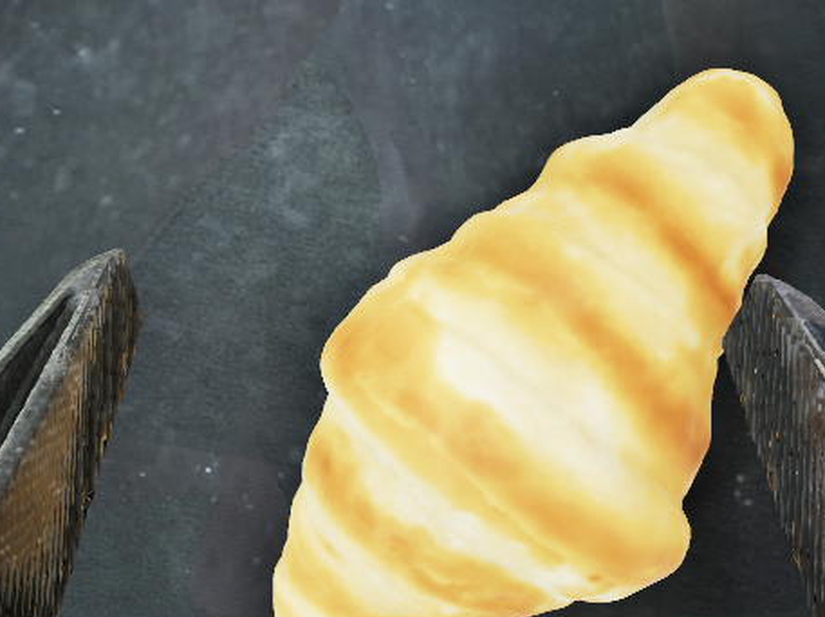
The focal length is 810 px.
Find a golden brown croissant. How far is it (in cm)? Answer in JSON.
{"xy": [537, 453], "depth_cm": 13.3}
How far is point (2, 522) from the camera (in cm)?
8.0
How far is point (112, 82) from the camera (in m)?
0.178
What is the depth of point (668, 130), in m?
0.155
